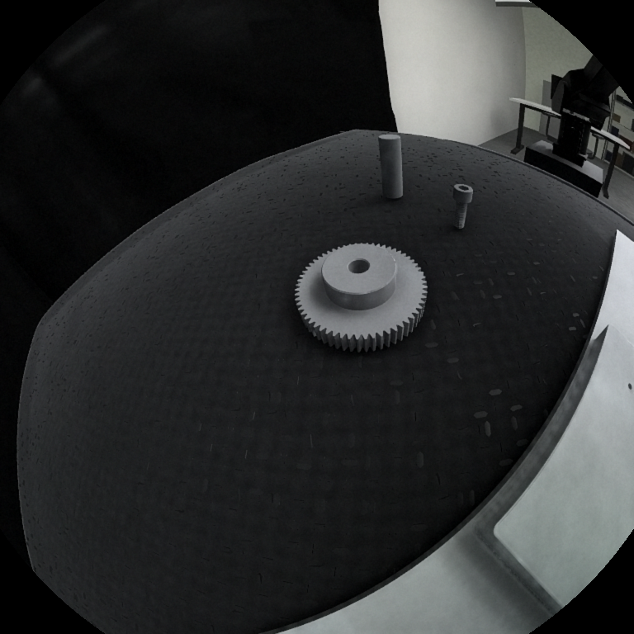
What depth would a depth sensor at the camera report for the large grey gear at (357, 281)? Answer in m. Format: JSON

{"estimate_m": 0.107}

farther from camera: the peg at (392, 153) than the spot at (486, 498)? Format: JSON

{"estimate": true}

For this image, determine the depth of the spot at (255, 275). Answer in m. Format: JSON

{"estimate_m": 0.159}

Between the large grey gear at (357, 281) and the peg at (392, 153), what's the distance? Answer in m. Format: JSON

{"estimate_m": 0.116}

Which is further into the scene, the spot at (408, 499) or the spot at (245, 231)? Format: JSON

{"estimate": "spot at (245, 231)"}

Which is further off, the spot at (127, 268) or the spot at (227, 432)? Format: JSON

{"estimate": "spot at (127, 268)"}

